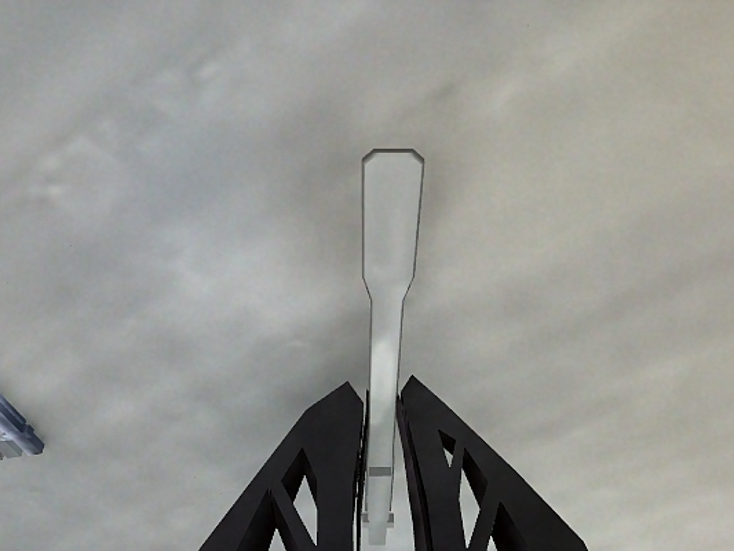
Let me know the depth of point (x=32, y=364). about 6.1 in
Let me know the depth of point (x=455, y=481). about 3.9 in
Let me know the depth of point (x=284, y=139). about 4.5 in
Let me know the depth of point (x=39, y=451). about 6.9 in
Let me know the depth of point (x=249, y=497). about 3.8 in
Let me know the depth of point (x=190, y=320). about 5.7 in
